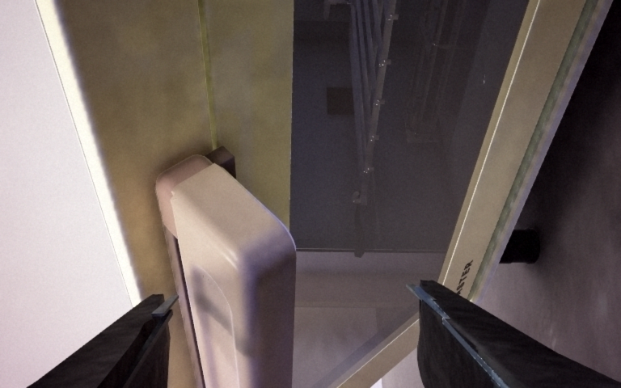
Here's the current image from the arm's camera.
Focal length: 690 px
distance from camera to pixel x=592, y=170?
28.7cm
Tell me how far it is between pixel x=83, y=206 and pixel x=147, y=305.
79.2cm
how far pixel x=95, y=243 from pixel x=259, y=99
85.8cm
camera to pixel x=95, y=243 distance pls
93.2cm
